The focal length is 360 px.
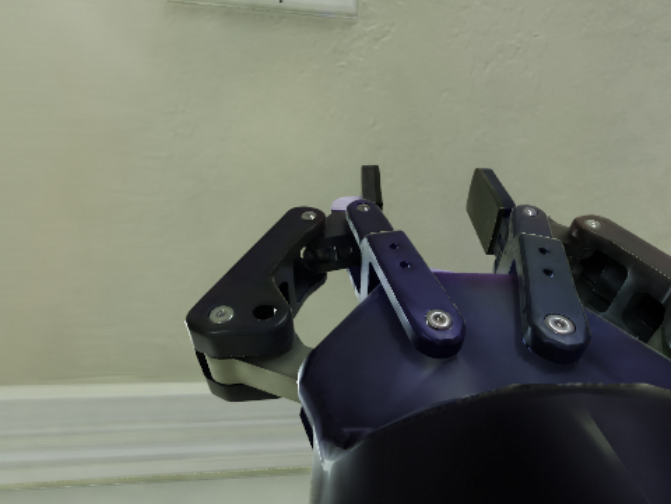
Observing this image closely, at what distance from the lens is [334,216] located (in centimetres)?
12.9

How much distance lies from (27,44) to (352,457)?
1.023 feet

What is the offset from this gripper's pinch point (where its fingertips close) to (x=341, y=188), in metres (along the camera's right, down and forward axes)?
(-0.036, -0.015, 0.091)

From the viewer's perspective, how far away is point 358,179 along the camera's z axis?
10.18 inches

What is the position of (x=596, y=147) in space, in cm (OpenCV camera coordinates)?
(20.3, -8.1, 27.3)

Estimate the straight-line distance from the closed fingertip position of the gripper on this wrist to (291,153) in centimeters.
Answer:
11.8

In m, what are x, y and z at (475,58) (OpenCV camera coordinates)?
(0.103, -0.141, 0.259)

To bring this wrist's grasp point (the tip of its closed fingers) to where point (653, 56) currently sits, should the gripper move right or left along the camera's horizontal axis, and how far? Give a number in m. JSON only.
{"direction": "right", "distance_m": 0.206}

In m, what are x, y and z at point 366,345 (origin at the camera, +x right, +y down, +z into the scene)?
(0.007, 0.020, 0.079)

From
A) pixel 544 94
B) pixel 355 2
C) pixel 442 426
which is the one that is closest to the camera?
pixel 442 426

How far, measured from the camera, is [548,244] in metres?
0.098

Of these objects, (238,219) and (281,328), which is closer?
(281,328)

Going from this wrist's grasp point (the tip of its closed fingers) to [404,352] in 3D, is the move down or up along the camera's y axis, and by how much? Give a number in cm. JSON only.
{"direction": "down", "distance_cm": 5.2}

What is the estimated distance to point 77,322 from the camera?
250 mm

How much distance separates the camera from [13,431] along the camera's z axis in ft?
0.775

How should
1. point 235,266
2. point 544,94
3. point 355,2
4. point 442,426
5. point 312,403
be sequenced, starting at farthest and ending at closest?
point 544,94 → point 355,2 → point 235,266 → point 312,403 → point 442,426

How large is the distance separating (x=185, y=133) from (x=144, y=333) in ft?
0.456

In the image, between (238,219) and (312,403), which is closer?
(312,403)

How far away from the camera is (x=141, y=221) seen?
248 millimetres

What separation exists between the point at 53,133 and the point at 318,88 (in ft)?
0.568

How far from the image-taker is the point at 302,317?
0.862 ft

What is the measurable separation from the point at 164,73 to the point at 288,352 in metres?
0.234

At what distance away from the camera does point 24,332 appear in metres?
0.247

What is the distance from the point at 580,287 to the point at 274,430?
0.216 m

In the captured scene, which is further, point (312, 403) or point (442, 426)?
point (312, 403)

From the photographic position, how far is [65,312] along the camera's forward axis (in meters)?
0.248

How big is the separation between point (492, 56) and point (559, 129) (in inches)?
2.96
